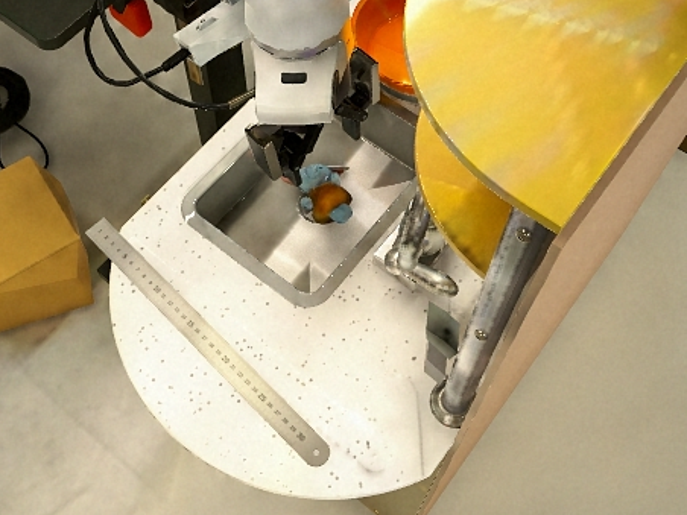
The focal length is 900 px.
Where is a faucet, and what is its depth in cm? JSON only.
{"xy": [417, 227], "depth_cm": 71.6}
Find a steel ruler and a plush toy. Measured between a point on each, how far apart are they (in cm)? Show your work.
Steel ruler: at (268, 410), depth ≈ 81.8 cm
Plush toy: at (330, 210), depth ≈ 97.4 cm
Offset in the image plane ≈ 18.3 cm
Depth offset = 97.4 - 81.8 = 15.6 cm
Straight-line distance = √(offset in the image plane² + depth offset²) = √(18.3² + 15.6²) = 24.0 cm
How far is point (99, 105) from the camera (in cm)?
169.2
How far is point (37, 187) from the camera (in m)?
1.394
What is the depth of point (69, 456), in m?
1.357
